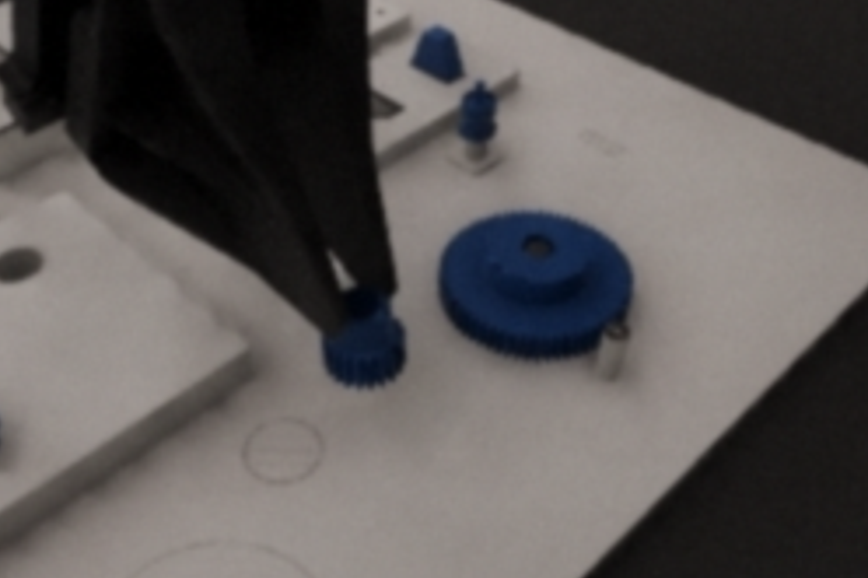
estimated width of the large blue gear at column 523, row 310: 6.2 centimetres
3D distance between the large blue gear at column 523, row 310 and the small blue gear at column 369, row 352: 7.2 centimetres
